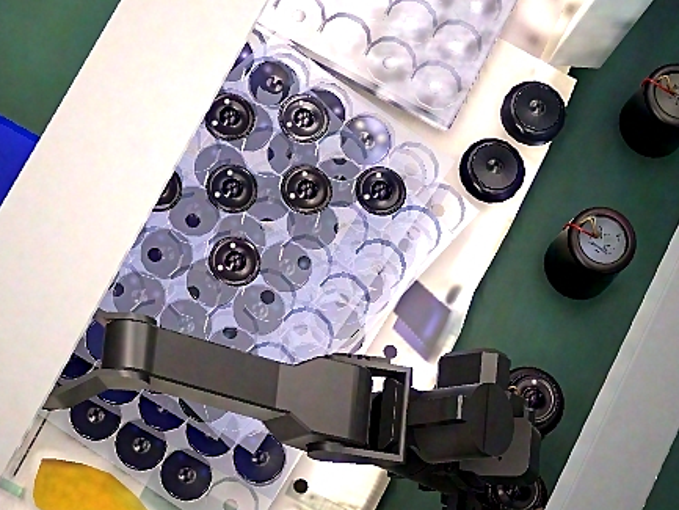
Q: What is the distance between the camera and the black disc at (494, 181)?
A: 7.9 feet.
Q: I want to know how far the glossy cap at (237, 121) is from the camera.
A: 7.7 feet.
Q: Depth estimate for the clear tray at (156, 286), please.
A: 7.5 feet.
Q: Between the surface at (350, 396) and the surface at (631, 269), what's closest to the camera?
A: The surface at (350, 396).
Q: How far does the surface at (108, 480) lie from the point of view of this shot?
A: 7.5 feet.
